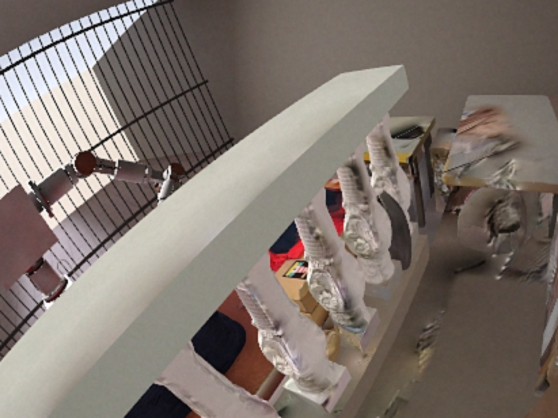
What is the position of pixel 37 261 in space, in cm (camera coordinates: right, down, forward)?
(-89.0, 18.0, 90.9)

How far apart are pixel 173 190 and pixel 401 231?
0.82m

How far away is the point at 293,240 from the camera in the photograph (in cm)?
108.9

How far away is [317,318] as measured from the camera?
0.84 m

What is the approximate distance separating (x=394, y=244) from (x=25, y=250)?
127.4cm

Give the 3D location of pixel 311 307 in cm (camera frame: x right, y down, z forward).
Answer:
(9.9, 30.3, 93.3)

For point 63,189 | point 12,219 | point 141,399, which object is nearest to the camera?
point 141,399

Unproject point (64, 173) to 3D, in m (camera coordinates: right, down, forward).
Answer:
(-0.804, -0.140, 0.988)

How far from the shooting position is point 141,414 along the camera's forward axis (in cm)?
65.0

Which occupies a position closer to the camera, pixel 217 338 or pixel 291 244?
pixel 217 338

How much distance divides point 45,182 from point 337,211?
111.7 cm

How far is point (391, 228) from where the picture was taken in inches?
36.42

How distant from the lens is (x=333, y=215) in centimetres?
112.4

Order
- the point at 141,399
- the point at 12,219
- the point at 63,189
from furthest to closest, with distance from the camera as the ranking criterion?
the point at 63,189, the point at 12,219, the point at 141,399

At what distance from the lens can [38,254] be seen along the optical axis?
0.90 metres

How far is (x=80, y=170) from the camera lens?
3.329ft

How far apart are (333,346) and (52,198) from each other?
1.09 metres

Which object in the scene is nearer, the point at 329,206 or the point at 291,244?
the point at 291,244

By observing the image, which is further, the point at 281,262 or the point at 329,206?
the point at 329,206

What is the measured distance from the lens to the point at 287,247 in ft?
3.56

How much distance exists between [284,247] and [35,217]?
91.2 cm

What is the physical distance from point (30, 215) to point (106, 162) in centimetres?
36.0

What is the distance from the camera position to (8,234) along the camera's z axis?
2.651 ft
